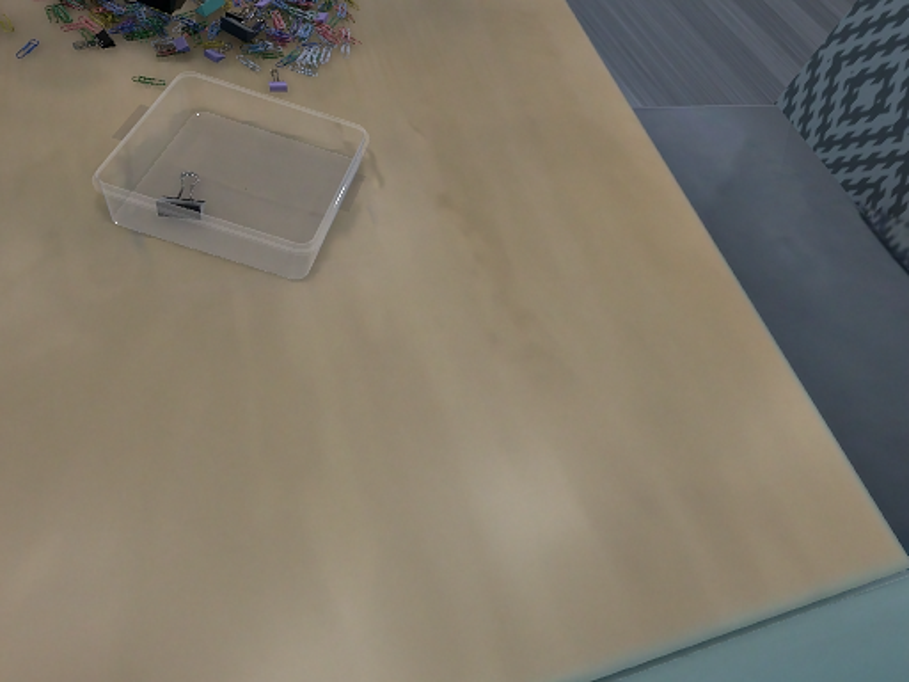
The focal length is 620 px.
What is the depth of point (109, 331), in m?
0.43
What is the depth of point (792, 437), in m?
0.50
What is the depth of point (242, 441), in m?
0.41
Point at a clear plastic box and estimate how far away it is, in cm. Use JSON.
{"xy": [196, 112], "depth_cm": 55.7}
